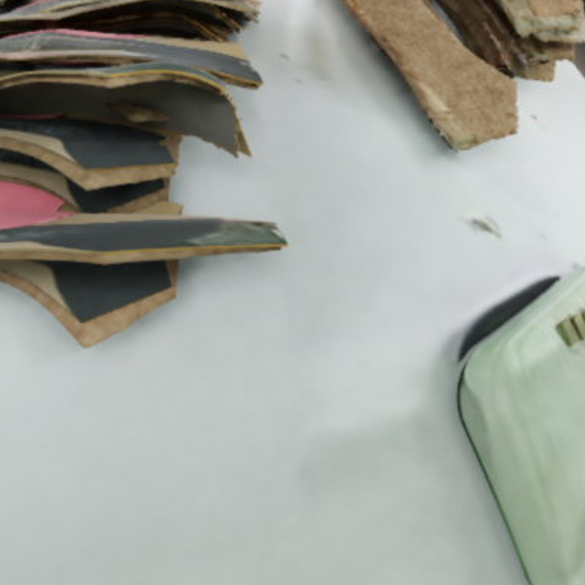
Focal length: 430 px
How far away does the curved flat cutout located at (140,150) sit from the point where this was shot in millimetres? 275
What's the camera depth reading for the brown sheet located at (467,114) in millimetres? 395
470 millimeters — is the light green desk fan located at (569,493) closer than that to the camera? Yes.
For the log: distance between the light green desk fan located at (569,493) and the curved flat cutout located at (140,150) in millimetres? 409
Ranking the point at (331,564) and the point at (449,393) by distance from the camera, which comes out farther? point at (449,393)
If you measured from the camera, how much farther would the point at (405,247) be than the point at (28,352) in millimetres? 110
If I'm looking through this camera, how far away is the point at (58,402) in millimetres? 252
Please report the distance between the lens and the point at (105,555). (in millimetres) 226
